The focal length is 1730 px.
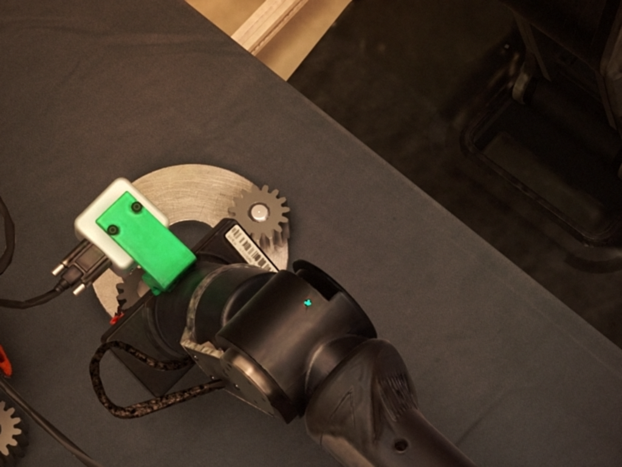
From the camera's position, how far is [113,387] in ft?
3.808

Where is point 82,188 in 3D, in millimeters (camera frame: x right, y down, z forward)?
(-161, -32, 1224)

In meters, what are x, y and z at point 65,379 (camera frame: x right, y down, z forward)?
(-0.165, 0.098, 1.165)

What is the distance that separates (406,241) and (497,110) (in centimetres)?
72.9

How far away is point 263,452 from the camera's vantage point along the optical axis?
1.137m

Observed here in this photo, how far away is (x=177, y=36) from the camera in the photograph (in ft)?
4.179

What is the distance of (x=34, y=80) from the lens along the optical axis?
1263 millimetres

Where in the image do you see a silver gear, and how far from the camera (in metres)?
(274, 228), 1.167 metres

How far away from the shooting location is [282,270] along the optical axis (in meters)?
0.899

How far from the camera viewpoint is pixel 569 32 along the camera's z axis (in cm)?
144.4

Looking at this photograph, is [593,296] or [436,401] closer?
[436,401]

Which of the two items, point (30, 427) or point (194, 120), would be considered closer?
point (30, 427)

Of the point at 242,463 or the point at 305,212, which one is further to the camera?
the point at 305,212

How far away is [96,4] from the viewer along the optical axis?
1288 mm

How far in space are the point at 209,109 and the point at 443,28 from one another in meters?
0.739

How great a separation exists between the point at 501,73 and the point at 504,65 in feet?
0.037

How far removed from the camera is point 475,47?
1925 millimetres

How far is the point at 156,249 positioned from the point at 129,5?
13.38 inches
